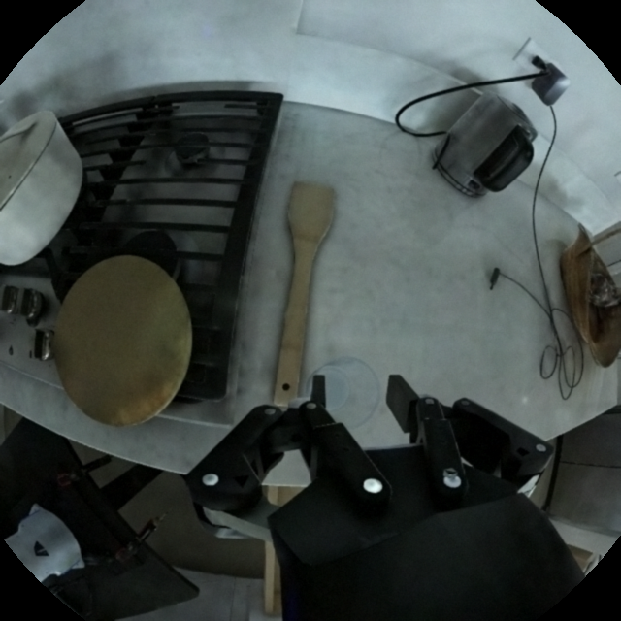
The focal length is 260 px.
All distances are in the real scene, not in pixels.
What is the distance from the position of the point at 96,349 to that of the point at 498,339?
537 millimetres

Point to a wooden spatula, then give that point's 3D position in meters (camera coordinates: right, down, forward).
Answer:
(306, 214), at (-0.006, -0.127, 0.334)

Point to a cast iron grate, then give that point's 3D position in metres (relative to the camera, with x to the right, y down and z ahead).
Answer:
[236,230], at (-0.081, -0.087, 0.270)

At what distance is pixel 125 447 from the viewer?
23.3 centimetres

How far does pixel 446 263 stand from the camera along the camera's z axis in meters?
0.36

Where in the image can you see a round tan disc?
(107, 378)

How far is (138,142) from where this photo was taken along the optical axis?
0.30 metres

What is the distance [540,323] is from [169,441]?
63.9cm

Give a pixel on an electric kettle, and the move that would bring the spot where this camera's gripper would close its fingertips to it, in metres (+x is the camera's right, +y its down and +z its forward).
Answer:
(478, 147), offset (0.251, -0.320, 0.154)

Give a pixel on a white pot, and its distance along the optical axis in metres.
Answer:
(36, 217), 0.172 metres

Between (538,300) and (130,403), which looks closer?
(130,403)

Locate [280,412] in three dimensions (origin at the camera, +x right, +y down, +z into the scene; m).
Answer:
(-0.013, 0.045, 0.110)

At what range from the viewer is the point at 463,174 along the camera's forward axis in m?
0.38

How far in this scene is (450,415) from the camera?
11.1 centimetres

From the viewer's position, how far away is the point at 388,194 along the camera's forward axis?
375mm

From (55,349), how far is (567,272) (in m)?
0.92

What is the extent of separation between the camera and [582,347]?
0.40 meters

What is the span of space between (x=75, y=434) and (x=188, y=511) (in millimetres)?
1147

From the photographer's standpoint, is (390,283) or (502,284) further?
(502,284)

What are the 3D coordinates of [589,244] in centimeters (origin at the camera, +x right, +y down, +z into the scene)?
(62.3, -14.8, 33.7)

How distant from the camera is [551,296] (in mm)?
403
